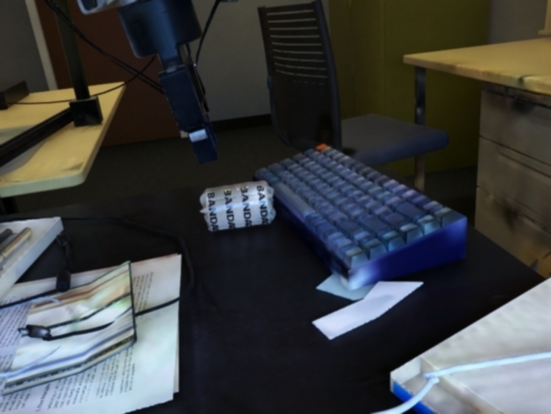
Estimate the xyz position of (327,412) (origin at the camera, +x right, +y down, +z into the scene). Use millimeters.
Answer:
(34, 132, 313)

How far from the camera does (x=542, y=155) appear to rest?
1253 millimetres

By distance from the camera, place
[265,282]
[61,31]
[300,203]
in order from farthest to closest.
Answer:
[61,31] → [300,203] → [265,282]

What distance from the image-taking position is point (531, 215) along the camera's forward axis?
4.364ft

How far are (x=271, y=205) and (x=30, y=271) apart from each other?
278 mm

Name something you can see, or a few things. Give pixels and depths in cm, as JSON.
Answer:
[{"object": "white cylinder", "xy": [261, 211], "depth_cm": 56.5}, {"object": "keyboard", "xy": [349, 234], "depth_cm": 46.5}, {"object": "white cord", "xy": [430, 380], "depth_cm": 28.8}, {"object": "black cable", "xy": [191, 287], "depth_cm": 45.5}, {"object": "paper slip", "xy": [350, 320], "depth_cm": 39.5}, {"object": "black chair", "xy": [293, 100], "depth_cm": 174.5}]

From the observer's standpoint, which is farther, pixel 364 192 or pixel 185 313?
pixel 364 192

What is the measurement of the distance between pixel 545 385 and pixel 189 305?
0.939 feet

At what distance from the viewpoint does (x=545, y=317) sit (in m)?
0.355

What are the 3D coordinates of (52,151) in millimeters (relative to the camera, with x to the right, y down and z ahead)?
(-437, -109, 952)

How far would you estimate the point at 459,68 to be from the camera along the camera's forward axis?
152.7 centimetres

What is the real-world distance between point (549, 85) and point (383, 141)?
0.659 metres

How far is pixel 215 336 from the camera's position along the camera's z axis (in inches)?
15.66

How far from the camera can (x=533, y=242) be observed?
4.400 feet

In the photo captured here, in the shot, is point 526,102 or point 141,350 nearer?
point 141,350

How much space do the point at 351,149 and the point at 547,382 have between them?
1432mm

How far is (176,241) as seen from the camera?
1.880 feet

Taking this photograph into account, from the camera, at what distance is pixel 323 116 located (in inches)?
63.80
